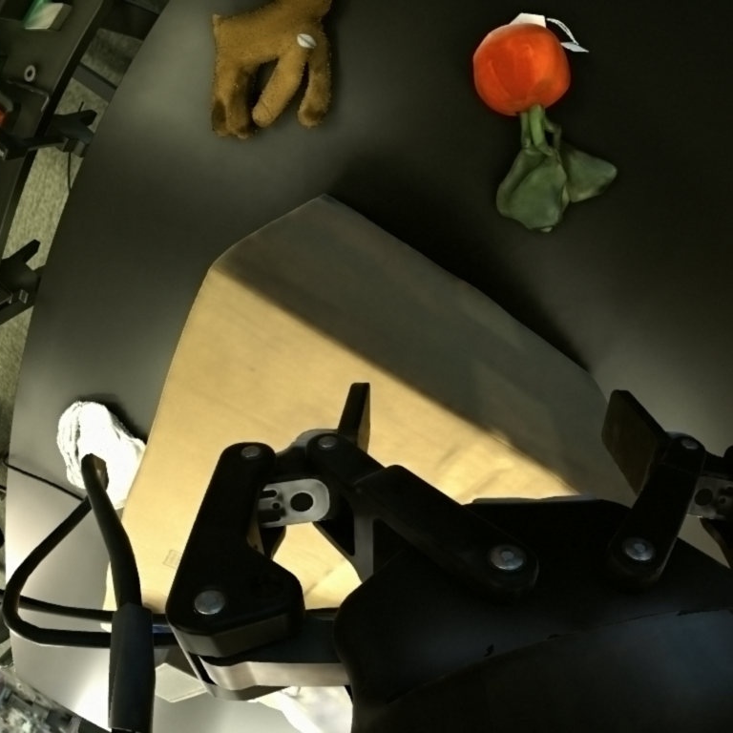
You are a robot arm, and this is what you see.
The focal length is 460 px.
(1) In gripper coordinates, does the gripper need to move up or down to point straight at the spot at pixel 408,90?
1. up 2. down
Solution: 1
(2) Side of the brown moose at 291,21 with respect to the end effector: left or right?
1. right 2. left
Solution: 2
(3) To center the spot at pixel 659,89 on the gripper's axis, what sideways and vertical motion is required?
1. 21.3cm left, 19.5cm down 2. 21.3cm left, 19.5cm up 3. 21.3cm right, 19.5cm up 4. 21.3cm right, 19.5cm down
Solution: 3
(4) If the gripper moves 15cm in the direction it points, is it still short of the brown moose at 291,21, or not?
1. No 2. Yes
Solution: 2
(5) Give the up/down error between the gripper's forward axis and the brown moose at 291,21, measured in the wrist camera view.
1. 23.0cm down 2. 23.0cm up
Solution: 2
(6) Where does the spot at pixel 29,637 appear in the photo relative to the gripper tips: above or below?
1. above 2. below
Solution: 2
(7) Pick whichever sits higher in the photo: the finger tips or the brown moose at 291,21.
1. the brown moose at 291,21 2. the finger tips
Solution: 1
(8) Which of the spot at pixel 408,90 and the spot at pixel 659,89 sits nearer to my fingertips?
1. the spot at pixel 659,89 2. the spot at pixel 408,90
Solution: 2
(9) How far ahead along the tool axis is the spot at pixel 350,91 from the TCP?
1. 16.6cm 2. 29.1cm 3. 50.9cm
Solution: 2
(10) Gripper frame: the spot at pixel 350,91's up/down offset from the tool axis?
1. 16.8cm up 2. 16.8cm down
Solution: 1
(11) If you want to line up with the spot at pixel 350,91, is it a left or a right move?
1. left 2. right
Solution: 1
